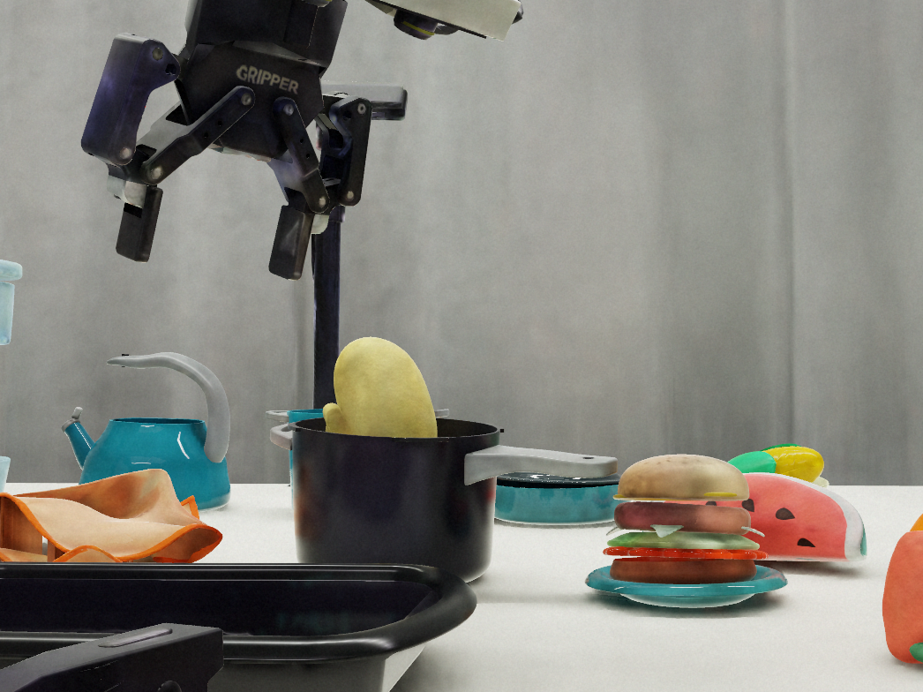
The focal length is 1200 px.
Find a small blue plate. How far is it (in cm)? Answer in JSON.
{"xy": [777, 582], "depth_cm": 57.9}
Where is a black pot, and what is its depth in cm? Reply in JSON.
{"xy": [446, 493], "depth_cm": 62.0}
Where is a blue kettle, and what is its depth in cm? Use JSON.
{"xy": [130, 448], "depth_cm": 97.0}
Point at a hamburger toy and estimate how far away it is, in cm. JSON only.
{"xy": [684, 538], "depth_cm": 57.2}
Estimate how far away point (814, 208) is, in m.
1.28
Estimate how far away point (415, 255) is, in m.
1.33
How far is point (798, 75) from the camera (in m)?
1.29
